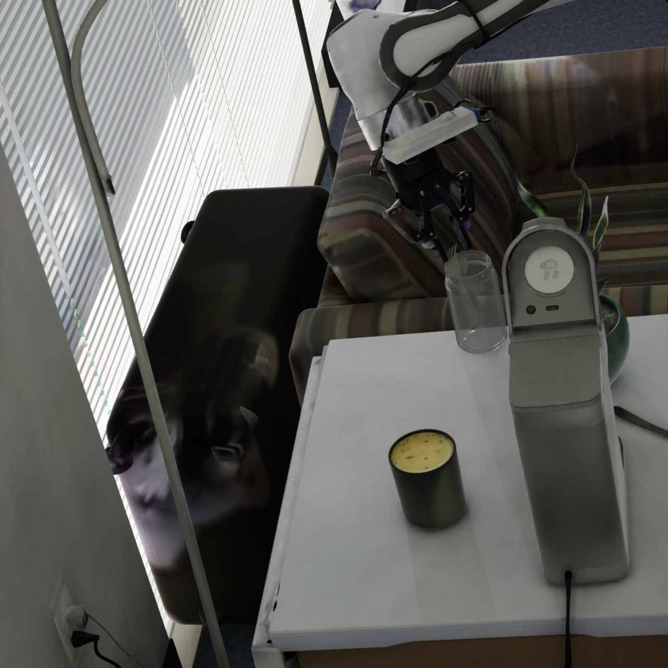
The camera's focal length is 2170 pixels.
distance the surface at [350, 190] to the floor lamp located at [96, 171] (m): 0.92
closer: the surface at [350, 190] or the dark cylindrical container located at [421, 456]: dark cylindrical container located at [421, 456]
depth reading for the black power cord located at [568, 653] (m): 2.66
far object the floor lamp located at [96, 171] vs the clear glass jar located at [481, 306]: clear glass jar
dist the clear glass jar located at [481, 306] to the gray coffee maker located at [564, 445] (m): 0.52
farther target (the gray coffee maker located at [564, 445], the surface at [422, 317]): surface at [422, 317]
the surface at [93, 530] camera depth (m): 3.29
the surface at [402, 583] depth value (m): 2.77
